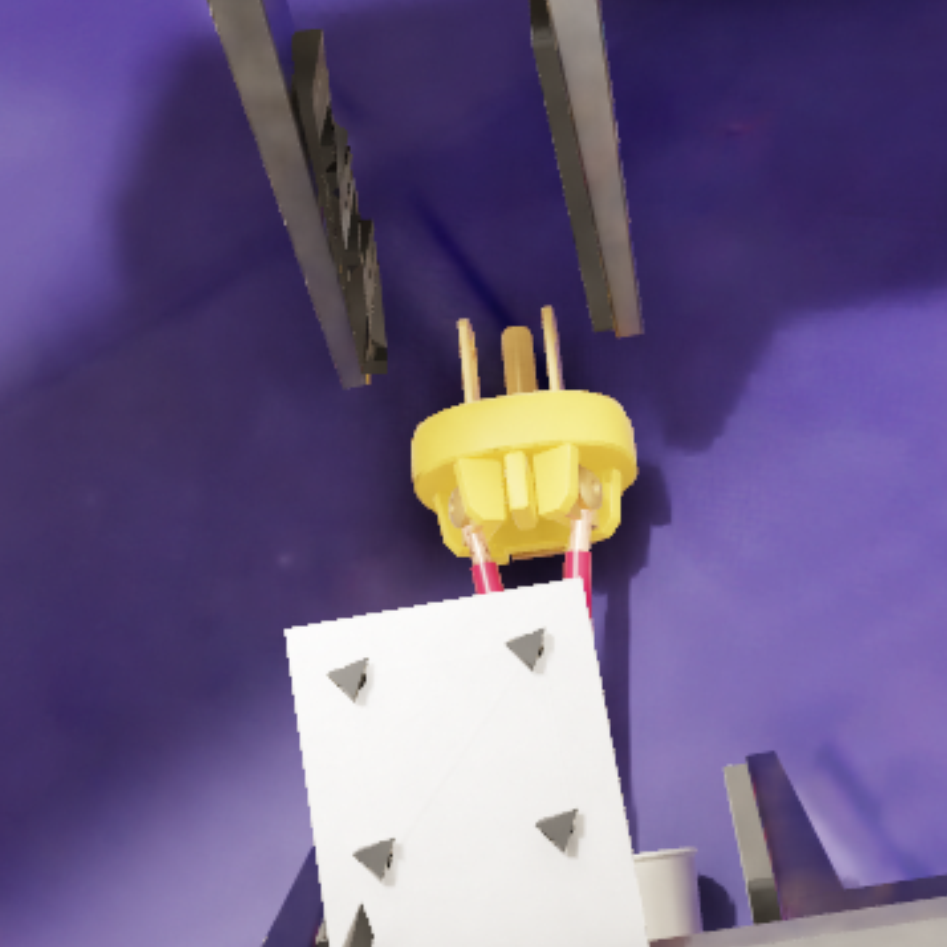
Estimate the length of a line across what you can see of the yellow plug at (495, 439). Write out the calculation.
Actual size ≈ 3.2 cm
Edge pixels: (411, 452), (628, 419)
Size in the image = sqrt((628 - 411)^2 + (452 - 419)^2) = 219 px
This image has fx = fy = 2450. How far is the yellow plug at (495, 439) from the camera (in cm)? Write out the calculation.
Distance = focal length * actual size / size in the image = 2450 * 3.2 / 219 = 35.8 cm
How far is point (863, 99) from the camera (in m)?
0.392
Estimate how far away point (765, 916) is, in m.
0.266
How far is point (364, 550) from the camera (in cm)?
37.9
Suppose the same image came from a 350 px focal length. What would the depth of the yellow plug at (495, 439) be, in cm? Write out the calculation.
Distance = focal length * actual size / size in the image = 350 * 3.2 / 219 = 5.1 cm
